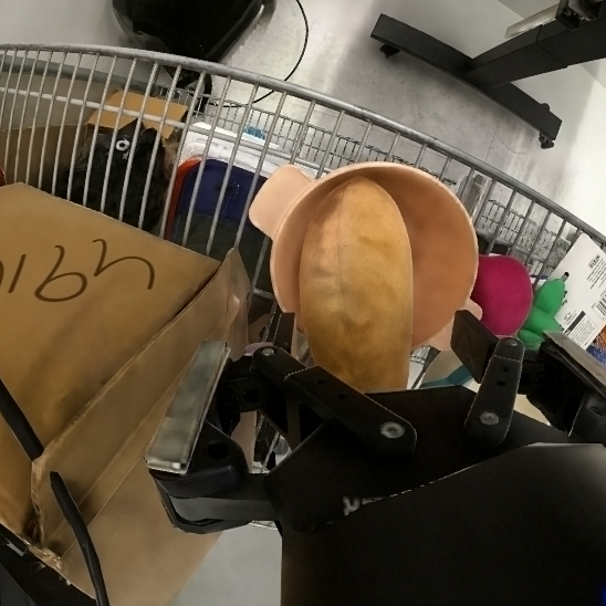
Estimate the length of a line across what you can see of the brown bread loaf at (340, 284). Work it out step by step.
Physical size: about 6.0 cm
Edge pixels: (299, 286), (412, 283)
Size in pixels = sqrt((412 - 299)^2 + (286 - 283)^2) = 113 px
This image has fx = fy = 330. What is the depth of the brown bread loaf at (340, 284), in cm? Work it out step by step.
Depth = focal length * physical size / size in pixels = 330 * 6.0 / 113 = 17.5 cm
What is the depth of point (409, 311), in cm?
16.9
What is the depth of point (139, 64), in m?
0.69
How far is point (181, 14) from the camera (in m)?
0.52
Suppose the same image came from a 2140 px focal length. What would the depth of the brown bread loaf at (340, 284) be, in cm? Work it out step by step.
Depth = focal length * physical size / size in pixels = 2140 * 6.0 / 113 = 113.6 cm
